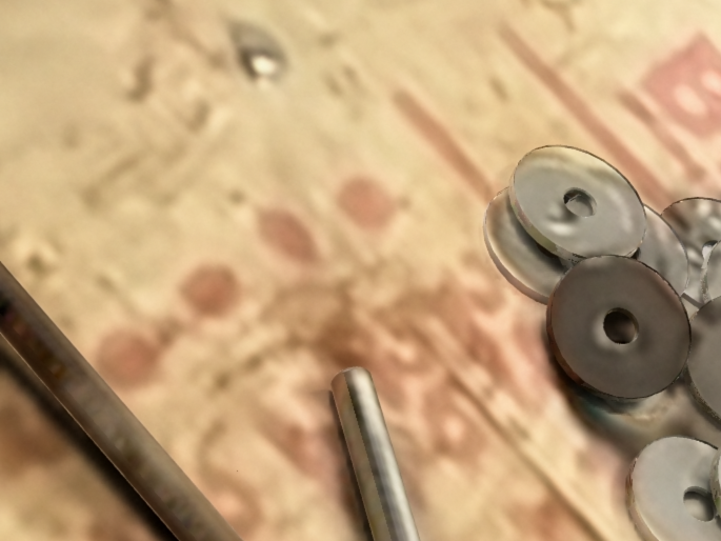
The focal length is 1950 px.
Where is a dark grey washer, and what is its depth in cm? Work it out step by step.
Position in the image: (568, 320)
Endpoints: (564, 274), (673, 383)
Span in the image = sqrt((673 - 564)**2 + (383 - 274)**2) = 154 px
Physical span ~ 2.8 cm
Distance from the camera = focal length * physical span / span in the image = 1950 * 2.8 / 154 = 35.5 cm
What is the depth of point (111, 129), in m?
0.346
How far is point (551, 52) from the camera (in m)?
0.405
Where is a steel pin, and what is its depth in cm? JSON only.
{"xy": [361, 429], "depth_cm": 32.1}
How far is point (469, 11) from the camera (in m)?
0.401
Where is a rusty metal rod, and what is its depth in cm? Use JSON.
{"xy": [38, 332], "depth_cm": 30.2}
